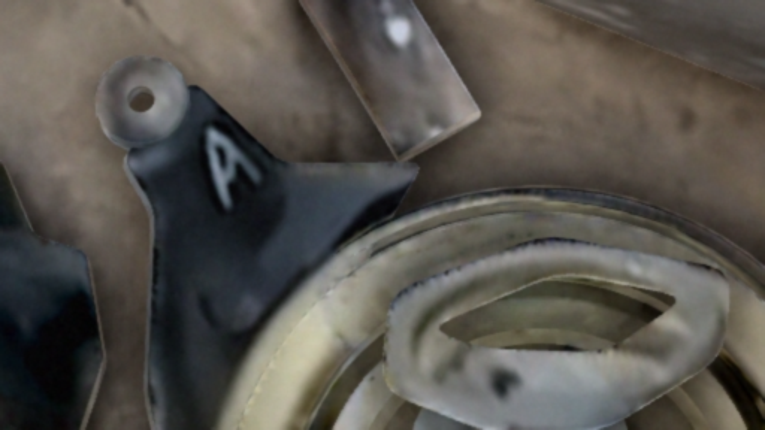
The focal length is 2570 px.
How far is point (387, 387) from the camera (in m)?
0.481
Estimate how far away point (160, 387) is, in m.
0.478
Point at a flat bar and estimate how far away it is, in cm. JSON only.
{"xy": [407, 67], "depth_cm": 50.5}
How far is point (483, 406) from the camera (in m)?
0.466
